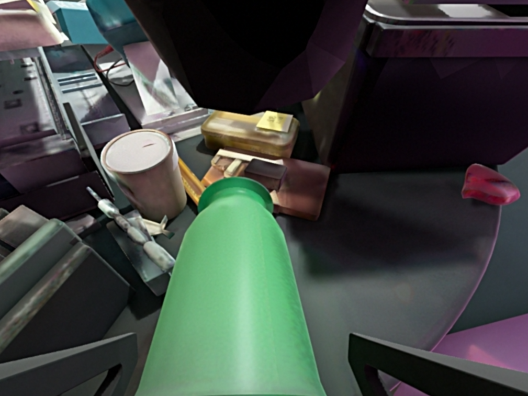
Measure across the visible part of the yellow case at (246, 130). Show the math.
Real span ≈ 11.0 cm
Endpoints: (201, 126), (297, 136)
Span in pixels = √((297 - 201)² + (136 - 126)²) = 97 px
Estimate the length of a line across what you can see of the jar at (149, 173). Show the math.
Real span ≈ 4.9 cm
Endpoints: (123, 192), (172, 158)
Span in pixels = √((172 - 123)² + (192 - 158)²) = 60 px
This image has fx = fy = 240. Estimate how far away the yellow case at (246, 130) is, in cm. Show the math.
Depth = focal length · real span / span in pixels = 240 · 11.0 / 97 = 27.2 cm
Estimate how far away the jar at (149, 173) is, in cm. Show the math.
Depth = focal length · real span / span in pixels = 240 · 4.9 / 60 = 19.6 cm
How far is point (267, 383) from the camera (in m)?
0.075
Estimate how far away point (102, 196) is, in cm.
21.8
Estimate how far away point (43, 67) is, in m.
0.255
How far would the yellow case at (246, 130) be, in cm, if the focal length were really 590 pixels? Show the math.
Depth = focal length · real span / span in pixels = 590 · 11.0 / 97 = 66.9 cm
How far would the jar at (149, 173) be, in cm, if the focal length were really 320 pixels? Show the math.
Depth = focal length · real span / span in pixels = 320 · 4.9 / 60 = 26.1 cm
